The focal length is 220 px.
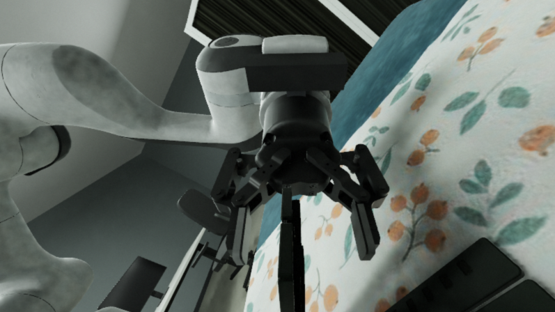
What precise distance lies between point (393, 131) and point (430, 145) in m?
0.083

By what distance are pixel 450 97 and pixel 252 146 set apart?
28.3cm

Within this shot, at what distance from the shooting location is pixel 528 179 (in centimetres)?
13.8

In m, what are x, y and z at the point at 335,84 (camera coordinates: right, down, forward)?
(0.056, -0.067, 0.202)

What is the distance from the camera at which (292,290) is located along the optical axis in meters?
0.079

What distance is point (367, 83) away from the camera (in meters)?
0.518

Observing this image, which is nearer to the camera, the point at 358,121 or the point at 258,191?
the point at 258,191

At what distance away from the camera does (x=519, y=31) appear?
208 millimetres

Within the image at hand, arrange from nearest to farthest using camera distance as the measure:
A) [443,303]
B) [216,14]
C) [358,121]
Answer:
1. [443,303]
2. [358,121]
3. [216,14]

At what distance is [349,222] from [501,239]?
16.8 cm

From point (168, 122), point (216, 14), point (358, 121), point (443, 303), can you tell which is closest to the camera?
point (443, 303)

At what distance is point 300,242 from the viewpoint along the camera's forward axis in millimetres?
128

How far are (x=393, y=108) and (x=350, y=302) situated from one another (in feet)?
0.949

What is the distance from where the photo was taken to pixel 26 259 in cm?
42.1

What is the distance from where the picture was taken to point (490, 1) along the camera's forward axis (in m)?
0.273

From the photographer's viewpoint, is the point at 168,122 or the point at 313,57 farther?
the point at 168,122

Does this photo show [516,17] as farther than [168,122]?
No

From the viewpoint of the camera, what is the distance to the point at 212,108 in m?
0.335

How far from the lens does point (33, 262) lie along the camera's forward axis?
43.0cm

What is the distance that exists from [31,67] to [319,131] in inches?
13.82

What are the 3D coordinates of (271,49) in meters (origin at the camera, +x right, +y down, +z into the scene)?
(-0.003, -0.100, 0.209)

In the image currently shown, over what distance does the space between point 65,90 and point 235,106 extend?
20.7 cm

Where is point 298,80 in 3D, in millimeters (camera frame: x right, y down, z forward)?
(21, -69, 201)
